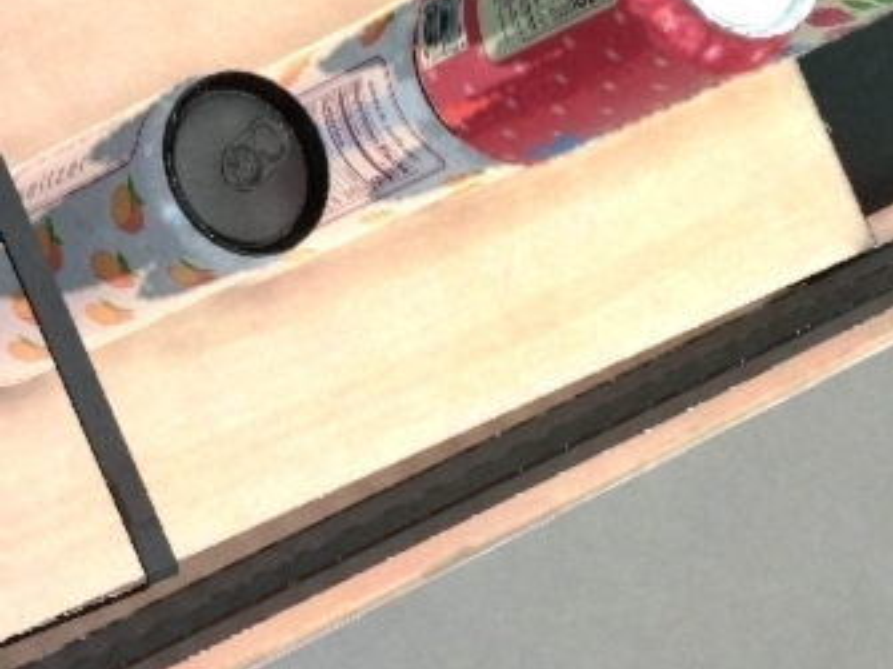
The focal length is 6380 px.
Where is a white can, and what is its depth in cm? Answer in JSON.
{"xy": [177, 177], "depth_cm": 177.6}
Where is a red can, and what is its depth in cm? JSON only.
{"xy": [526, 51], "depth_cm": 178.3}
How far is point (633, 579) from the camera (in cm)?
314.3
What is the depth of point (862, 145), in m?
2.190
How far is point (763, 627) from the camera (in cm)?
318.5
